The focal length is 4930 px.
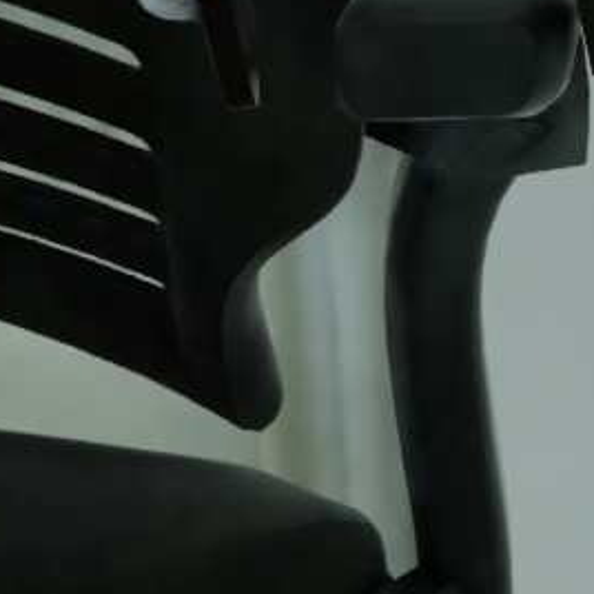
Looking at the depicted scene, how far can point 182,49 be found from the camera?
3.838ft

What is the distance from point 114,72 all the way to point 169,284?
72mm

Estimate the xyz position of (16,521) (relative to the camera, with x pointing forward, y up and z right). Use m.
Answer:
(1.364, -0.062, -0.077)

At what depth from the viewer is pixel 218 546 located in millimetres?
1318

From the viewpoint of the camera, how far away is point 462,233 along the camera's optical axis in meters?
1.205

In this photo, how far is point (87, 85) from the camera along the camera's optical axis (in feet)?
3.941

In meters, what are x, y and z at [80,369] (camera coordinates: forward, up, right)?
(1.616, -0.024, -0.071)

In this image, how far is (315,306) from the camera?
162.1 cm

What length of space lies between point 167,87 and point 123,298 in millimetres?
97

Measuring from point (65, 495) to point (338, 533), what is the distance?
90 millimetres

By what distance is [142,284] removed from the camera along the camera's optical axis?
4.124ft

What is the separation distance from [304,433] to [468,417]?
40.2 centimetres

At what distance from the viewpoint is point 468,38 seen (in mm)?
982

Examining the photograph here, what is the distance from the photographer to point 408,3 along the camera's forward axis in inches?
39.05

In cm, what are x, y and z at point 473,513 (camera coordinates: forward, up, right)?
(128.6, -5.6, 4.6)

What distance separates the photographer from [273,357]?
1264 mm
